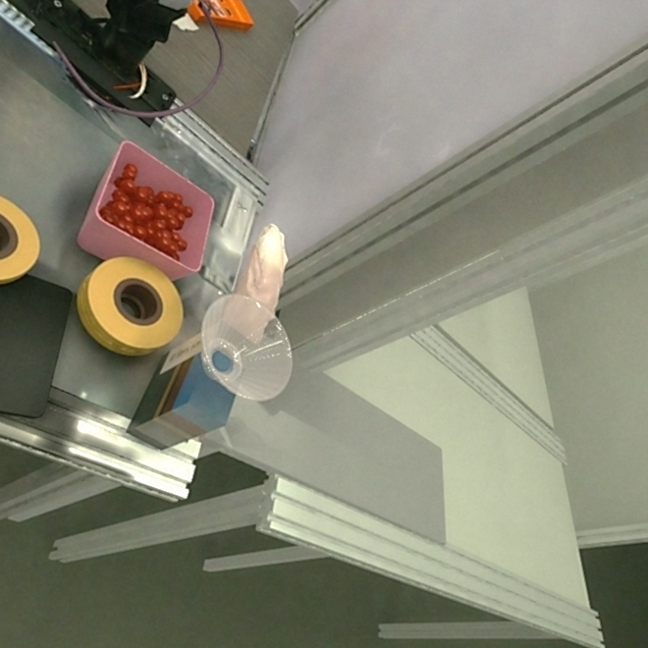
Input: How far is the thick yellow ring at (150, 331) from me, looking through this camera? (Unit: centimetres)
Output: around 58.1 cm
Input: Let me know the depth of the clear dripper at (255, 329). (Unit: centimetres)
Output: around 54.7 cm
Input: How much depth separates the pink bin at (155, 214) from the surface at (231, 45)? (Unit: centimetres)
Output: around 40.2 cm
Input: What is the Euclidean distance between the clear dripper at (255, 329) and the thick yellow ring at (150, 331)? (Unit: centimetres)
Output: around 13.1 cm
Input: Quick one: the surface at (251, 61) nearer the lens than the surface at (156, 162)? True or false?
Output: false
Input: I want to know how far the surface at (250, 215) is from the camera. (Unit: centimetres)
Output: around 86.5 cm
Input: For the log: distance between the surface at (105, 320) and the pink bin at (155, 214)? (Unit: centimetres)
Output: around 16.1 cm
